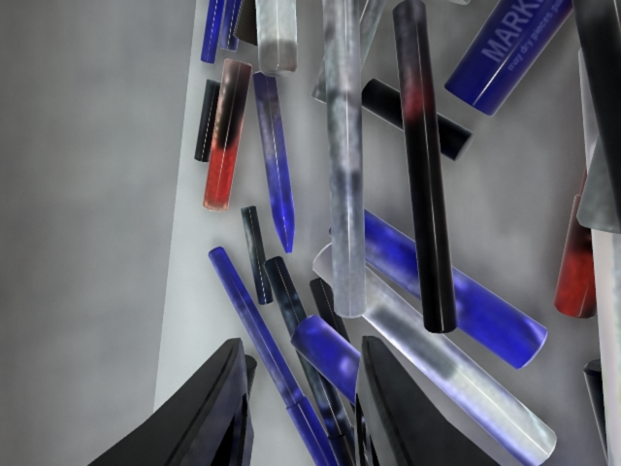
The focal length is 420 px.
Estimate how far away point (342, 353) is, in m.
0.162
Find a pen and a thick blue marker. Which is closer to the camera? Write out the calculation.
Pen: at (329, 349), depth ~ 16.3 cm
Thick blue marker: at (501, 60), depth ~ 12.1 cm
Compare the depths: 12.1 < 16.3
Closer: thick blue marker
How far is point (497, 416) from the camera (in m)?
0.144
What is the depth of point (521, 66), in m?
0.122
